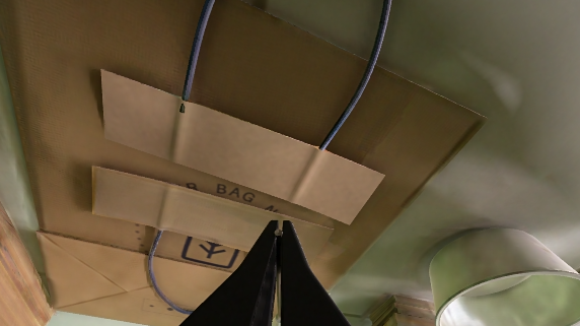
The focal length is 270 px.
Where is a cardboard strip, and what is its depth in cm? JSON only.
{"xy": [328, 184], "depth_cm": 17.0}
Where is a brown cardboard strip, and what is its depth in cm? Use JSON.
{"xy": [122, 190], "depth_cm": 17.0}
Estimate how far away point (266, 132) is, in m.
0.150
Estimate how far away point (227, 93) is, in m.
0.143
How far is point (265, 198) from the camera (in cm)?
18.5
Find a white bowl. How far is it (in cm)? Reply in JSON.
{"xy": [501, 288], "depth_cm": 24.2}
